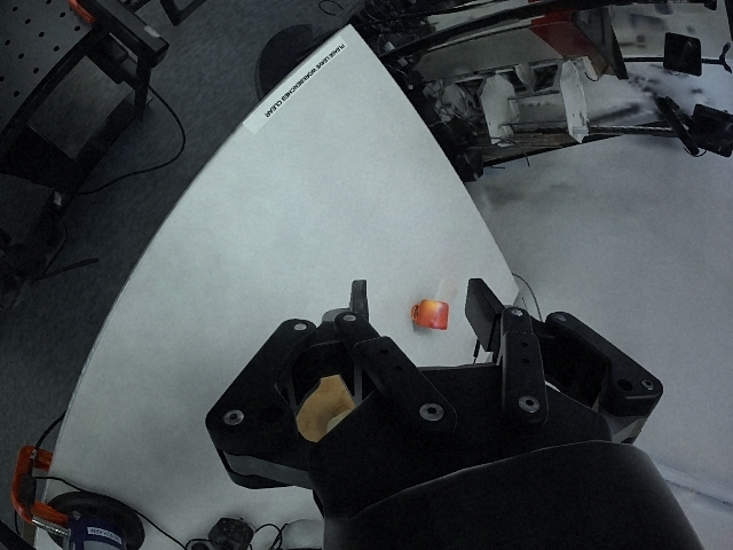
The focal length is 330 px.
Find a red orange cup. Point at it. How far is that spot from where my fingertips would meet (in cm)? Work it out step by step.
Where the fingertips would meet: at (416, 293), depth: about 17.2 cm
Red orange cup: at (427, 307), depth: about 55.1 cm
Ahead = object depth - fingertip depth = 55.1 - 17.2 = 37.9 cm
Right of the fingertips: about 7.7 cm
Down from the fingertips: about 4.5 cm
Straight-line distance = sqrt(ahead^2 + right^2 + down^2) = sqrt(37.9^2 + 7.7^2 + 4.5^2) = 38.9 cm
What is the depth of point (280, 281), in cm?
40.4
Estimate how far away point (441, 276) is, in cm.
60.8
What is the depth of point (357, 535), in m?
0.040
